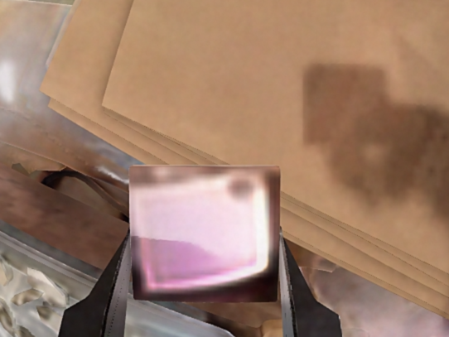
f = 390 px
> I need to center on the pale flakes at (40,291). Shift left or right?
That's left.
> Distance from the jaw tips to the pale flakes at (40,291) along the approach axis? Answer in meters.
Approximately 0.014 meters.
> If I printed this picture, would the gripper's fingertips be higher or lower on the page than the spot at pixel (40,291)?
The gripper's fingertips are higher in the picture.
